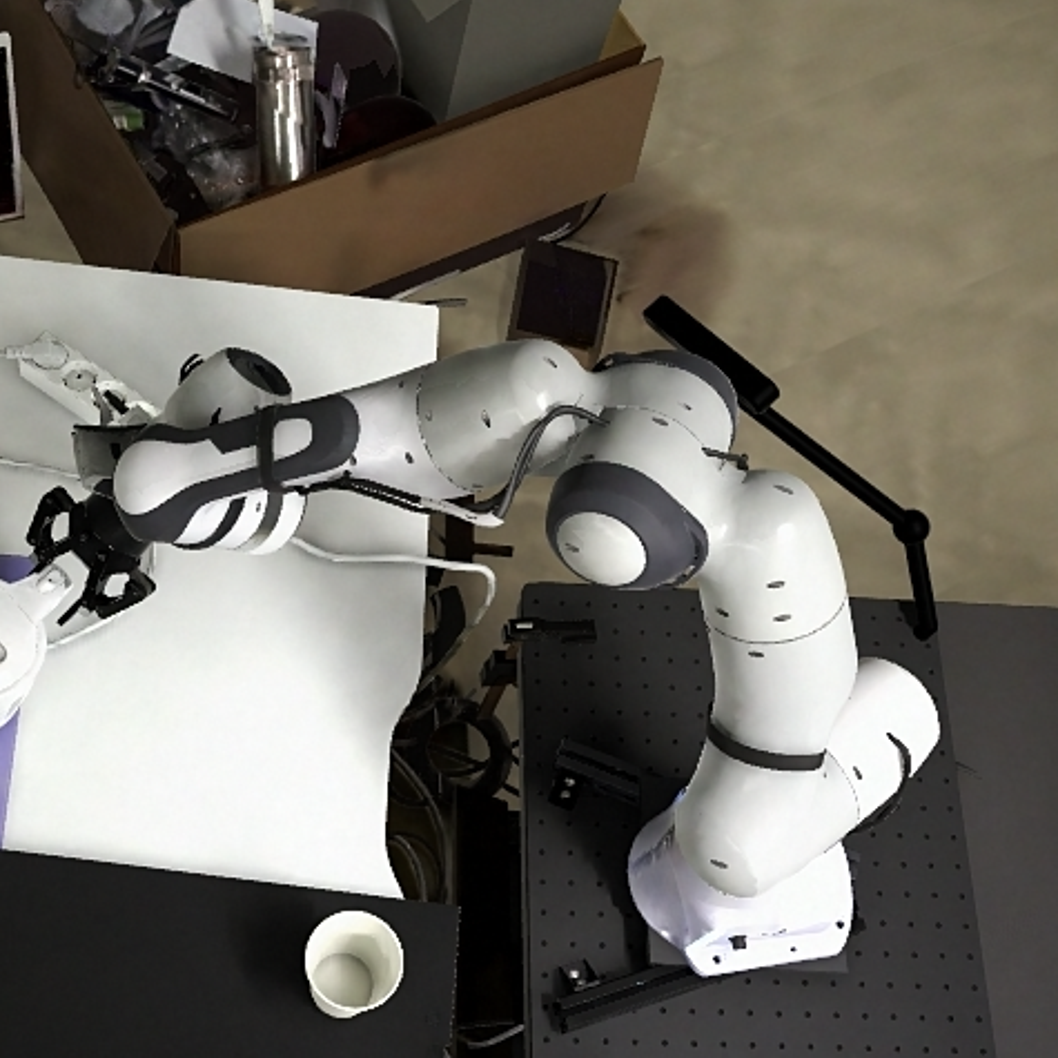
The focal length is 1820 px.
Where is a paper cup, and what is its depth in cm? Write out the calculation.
Position in the image: (344, 963)
Endpoints: (334, 915), (371, 1008)
Size in pixels = √((371 − 334)² + (1008 − 915)²) = 100 px
True size ≈ 9.2 cm
Distance from the camera = focal length × true size / size in pixels = 1820 × 9.2 / 100 = 167.4 cm
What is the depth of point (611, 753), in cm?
189.8
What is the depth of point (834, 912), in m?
1.743
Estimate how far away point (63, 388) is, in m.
2.019
